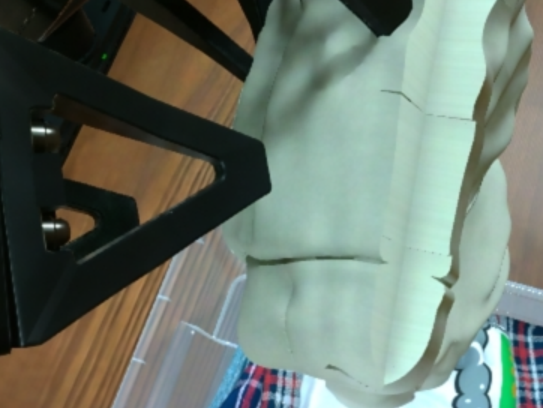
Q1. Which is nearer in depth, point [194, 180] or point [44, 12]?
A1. point [44, 12]

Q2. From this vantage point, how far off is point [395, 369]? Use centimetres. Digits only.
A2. 23.9

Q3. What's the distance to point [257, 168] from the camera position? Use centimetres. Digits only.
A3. 20.8

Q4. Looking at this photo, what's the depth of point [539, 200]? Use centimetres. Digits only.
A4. 73.8

